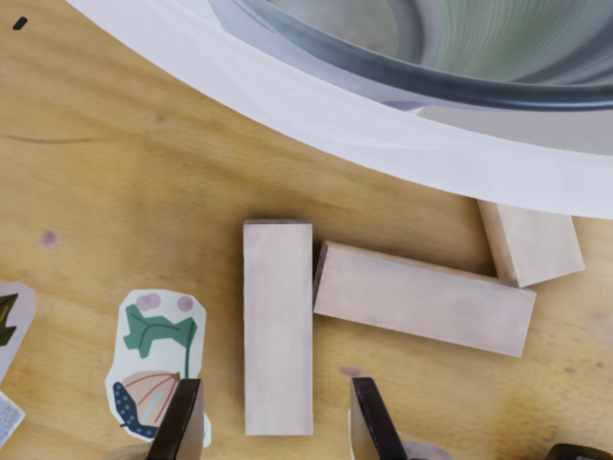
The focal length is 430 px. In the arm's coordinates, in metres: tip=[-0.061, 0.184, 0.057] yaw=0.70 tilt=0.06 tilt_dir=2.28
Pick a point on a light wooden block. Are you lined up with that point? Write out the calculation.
Light wooden block: at (269, 305)
Spot straight below the gripper: (276, 373)
Gap right in the image ≈ -0.003 m
Gap up in the image ≈ 0.025 m
Image right, in the arm's axes = (cos(yaw), sin(yaw)) = (cos(0.70), sin(0.70)) = (0.765, 0.644)
Image up, in the arm's axes = (-sin(yaw), cos(yaw)) = (-0.644, 0.765)
Move = gap right × image right + gap up × image up = -0.003 × (0.765, 0.644) + 0.025 × (-0.644, 0.765) = (-0.018, 0.017) m
New position = tip + move = (-0.061, 0.184) + (-0.018, 0.017) = (-0.079, 0.201) m
Distance to move = √((-0.018)² + 0.017²) = 0.025 m
Lined up (within 0.02 m)? 0.025 ≥ 0.02, so no
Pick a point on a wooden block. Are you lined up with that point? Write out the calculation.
Wooden block: at (341, 290)
Spot straight below the gripper: (276, 373)
Gap right in the image ≈ 0.022 m
Gap up in the image ≈ 0.030 m
Image right, in the arm's axes = (cos(yaw), sin(yaw)) = (cos(0.70), sin(0.70)) = (0.765, 0.644)
Image up, in the arm's axes = (-sin(yaw), cos(yaw)) = (-0.644, 0.765)
Move = gap right × image right + gap up × image up = 0.022 × (0.765, 0.644) + 0.030 × (-0.644, 0.765) = (-0.002, 0.037) m
New position = tip + move = (-0.061, 0.184) + (-0.002, 0.037) = (-0.063, 0.221) m
Distance to move = √((-0.002)² + 0.037²) = 0.037 m
Lined up (within 0.02 m)? 0.037 ≥ 0.02, so no
